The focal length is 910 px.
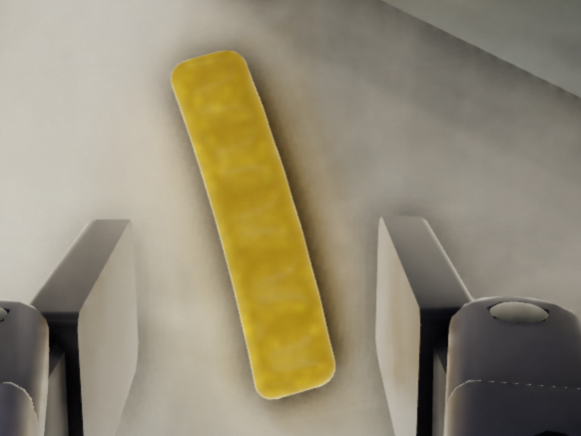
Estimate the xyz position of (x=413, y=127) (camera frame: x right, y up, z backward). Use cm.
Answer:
(2.0, 1.5, -14.7)

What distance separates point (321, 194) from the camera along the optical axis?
0.145 metres

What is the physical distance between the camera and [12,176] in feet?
0.476

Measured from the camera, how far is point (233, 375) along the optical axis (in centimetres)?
13.9

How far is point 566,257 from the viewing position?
143 millimetres

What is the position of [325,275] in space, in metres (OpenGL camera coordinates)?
(0.006, -0.009, -0.142)

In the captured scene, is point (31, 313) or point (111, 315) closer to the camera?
point (31, 313)

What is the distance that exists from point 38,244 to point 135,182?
18 millimetres

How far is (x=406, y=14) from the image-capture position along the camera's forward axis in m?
0.151

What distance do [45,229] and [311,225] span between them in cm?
4.2

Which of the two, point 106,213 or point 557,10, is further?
point 106,213

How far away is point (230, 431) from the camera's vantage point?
0.452 feet

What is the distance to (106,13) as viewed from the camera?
0.494 ft

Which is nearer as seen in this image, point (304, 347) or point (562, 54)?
point (562, 54)

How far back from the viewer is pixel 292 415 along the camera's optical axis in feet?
0.453

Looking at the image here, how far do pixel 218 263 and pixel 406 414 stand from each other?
0.172ft

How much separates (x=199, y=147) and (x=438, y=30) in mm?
46
